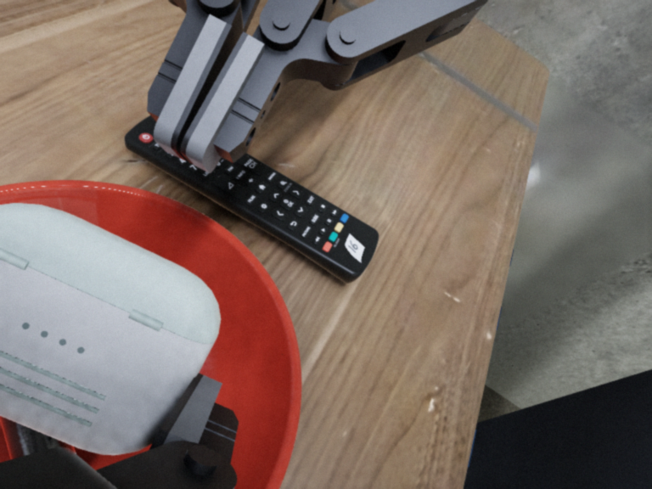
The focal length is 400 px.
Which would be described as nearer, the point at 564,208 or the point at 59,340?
the point at 59,340

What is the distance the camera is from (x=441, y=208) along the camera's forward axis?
345 millimetres

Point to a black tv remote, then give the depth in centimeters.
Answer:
[356,240], 25.9 centimeters

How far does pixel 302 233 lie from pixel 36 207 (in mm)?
165

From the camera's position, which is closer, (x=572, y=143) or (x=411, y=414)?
(x=411, y=414)

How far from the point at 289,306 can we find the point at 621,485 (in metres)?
0.35

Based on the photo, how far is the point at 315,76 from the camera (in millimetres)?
130

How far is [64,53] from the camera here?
28.6 centimetres

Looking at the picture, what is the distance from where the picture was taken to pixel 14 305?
84 millimetres

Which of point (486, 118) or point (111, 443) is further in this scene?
point (486, 118)

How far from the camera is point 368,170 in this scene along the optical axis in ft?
1.11

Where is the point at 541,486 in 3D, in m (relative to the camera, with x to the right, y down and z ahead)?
(0.227, 0.255, 0.426)

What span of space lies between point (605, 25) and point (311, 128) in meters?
0.54

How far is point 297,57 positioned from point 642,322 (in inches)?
42.27

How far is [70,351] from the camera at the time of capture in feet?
0.28

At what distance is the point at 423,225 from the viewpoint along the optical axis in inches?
12.80

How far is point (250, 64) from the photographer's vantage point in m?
0.11

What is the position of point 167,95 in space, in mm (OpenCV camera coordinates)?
(-44, -42, 113)
